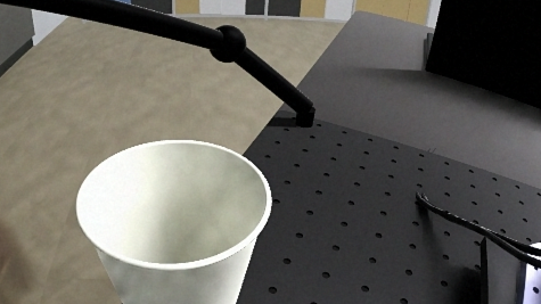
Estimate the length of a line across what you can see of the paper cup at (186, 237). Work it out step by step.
Physical span ≈ 8.4 cm
Edges: (110, 280), (270, 192)
Apparent span = √((270 − 110)² + (280 − 192)²) = 183 px
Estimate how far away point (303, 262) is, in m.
0.28
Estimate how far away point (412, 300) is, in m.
0.24
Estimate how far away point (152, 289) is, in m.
0.16
